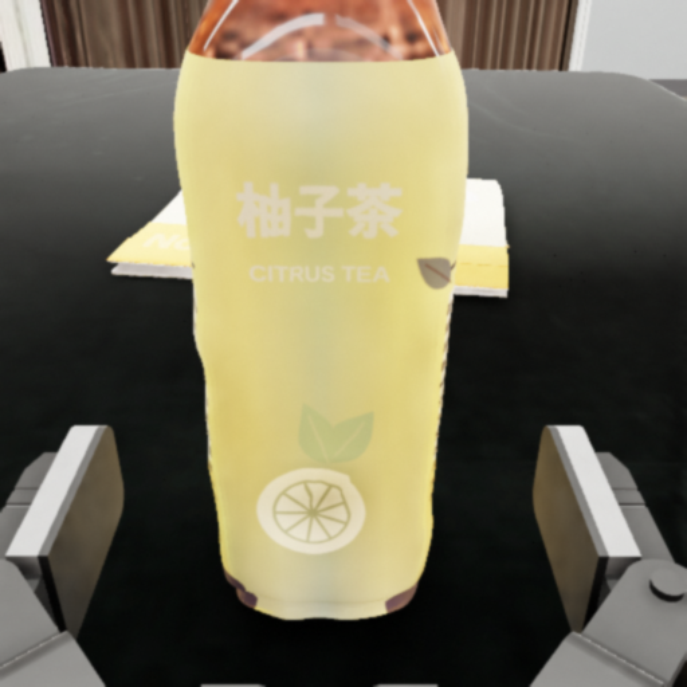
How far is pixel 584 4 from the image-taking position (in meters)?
1.366

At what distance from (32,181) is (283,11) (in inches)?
17.98

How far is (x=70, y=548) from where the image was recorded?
13.0 cm

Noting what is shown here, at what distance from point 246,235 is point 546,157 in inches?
19.22

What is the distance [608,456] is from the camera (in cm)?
14.8

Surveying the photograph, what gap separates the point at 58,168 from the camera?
571 mm

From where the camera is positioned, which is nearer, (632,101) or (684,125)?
(684,125)

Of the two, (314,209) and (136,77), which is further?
(136,77)

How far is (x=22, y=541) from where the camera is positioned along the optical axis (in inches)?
4.83

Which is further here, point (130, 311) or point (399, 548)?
point (130, 311)

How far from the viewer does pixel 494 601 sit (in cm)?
23.2

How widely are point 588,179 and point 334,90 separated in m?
0.452

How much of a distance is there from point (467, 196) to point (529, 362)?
0.183m

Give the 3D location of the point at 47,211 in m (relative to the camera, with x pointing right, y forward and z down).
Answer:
(-0.191, 0.498, -0.085)

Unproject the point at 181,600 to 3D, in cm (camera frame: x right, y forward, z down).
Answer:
(-4.8, 23.2, 7.7)

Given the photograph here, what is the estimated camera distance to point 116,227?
476 mm

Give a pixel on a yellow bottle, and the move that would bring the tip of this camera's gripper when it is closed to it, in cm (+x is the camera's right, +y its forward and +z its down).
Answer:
(278, 106), offset (-0.9, -1.6, -6.6)

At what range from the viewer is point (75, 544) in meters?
0.133
